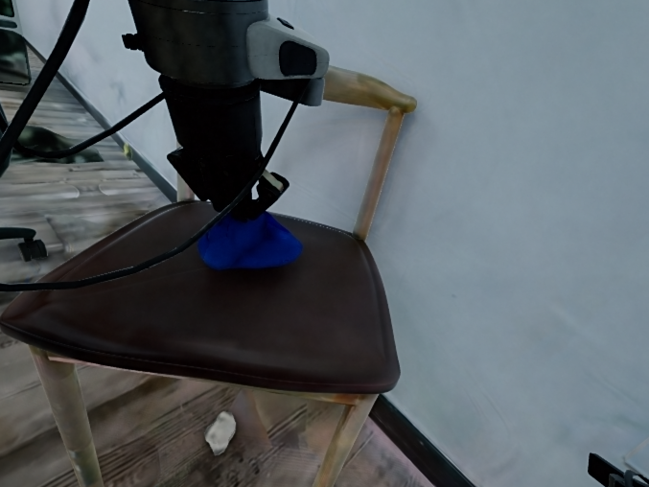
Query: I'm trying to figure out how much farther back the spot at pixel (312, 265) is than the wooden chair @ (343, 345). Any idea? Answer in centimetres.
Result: About 11.6 cm.
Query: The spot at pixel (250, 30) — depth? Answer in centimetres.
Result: About 18.5 cm.
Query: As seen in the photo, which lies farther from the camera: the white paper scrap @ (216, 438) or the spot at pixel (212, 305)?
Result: The white paper scrap @ (216, 438).
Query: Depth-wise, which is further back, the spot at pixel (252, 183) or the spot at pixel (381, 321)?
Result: The spot at pixel (381, 321).
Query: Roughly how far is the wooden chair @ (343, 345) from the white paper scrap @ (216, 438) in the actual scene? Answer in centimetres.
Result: About 44.5 cm.
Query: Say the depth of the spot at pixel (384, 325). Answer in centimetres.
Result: About 37.9 cm.
